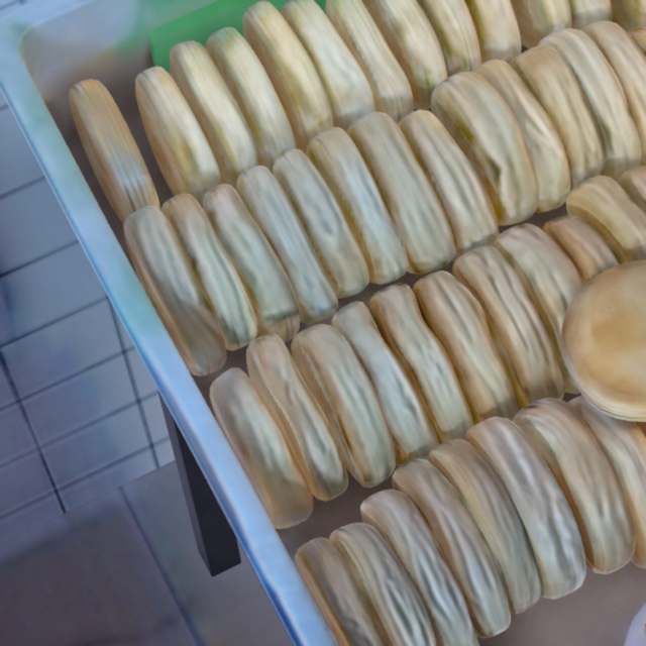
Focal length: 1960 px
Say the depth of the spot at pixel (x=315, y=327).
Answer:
109cm
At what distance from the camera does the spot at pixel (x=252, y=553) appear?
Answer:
100cm
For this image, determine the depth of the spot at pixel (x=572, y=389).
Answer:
111cm
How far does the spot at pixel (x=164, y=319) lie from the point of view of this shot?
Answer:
113cm
